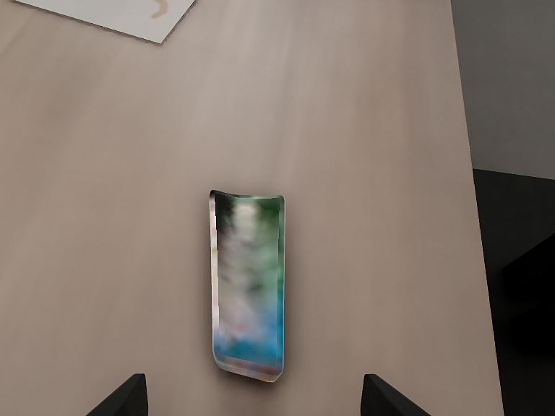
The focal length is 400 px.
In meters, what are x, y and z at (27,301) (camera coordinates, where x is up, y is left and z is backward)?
(-0.045, 0.121, -0.183)

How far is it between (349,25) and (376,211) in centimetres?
16.2

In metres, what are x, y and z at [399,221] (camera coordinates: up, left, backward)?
(-0.007, -0.065, -0.222)

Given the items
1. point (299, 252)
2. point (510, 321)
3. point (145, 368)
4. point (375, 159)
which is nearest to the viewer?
point (145, 368)

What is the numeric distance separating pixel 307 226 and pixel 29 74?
0.708ft

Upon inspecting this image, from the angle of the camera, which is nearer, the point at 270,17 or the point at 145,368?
the point at 145,368

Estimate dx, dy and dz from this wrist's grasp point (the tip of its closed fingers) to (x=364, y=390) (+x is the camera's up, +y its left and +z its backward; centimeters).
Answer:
(0.2, -3.0, 0.0)

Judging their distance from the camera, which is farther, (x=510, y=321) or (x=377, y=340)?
(x=510, y=321)

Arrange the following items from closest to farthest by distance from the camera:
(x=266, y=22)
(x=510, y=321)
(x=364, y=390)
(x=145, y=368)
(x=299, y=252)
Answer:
(x=364, y=390)
(x=145, y=368)
(x=299, y=252)
(x=266, y=22)
(x=510, y=321)

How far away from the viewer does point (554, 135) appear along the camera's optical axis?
130.1 centimetres

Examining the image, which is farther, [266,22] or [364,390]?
[266,22]

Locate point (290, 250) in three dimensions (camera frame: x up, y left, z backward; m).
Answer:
(-0.022, -0.006, -0.208)

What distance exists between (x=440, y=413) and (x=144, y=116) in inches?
8.76

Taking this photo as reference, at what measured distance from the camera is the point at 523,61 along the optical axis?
147.1cm

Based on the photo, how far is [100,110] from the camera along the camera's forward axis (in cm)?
24.7

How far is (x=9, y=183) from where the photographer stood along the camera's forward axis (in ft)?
0.70

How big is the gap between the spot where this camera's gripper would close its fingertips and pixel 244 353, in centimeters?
4.9

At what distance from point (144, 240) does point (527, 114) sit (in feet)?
4.77

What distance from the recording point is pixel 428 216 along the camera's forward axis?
225mm

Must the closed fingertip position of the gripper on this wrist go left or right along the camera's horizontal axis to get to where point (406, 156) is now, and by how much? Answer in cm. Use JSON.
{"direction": "right", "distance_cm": 8.2}

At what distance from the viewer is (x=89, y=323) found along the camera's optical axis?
18.0 centimetres

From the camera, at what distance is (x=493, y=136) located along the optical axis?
1.28 meters

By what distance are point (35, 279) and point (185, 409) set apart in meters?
0.10

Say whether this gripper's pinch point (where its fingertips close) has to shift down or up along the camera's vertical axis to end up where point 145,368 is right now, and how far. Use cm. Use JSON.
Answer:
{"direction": "down", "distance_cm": 2.0}

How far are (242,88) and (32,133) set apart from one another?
135 mm

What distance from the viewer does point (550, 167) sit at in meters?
1.23

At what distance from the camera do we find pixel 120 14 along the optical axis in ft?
0.96
